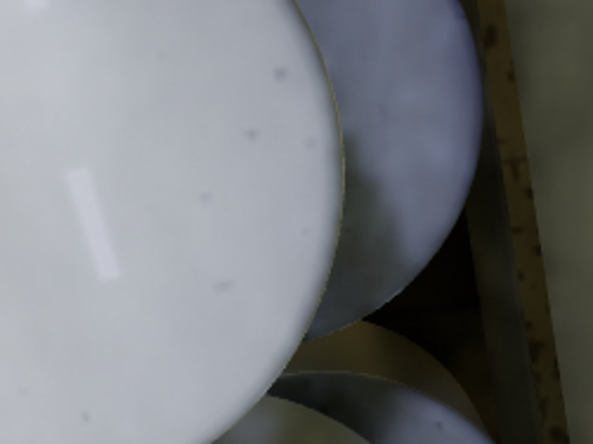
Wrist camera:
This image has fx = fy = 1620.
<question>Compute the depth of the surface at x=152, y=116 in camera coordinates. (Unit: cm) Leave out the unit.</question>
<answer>21.3</answer>
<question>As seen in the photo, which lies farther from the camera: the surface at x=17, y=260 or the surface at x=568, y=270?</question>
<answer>surface at x=568, y=270</answer>
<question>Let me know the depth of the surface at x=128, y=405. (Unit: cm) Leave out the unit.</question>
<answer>22.0</answer>
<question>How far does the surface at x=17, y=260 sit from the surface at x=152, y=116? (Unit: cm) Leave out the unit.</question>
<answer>2.6</answer>
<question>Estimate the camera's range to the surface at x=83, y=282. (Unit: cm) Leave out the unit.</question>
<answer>21.5</answer>
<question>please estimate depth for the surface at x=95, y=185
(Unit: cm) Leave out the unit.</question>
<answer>21.3</answer>
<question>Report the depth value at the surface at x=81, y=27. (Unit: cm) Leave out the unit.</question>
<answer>21.2</answer>
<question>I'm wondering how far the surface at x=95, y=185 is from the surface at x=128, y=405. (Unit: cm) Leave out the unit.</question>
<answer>3.0</answer>
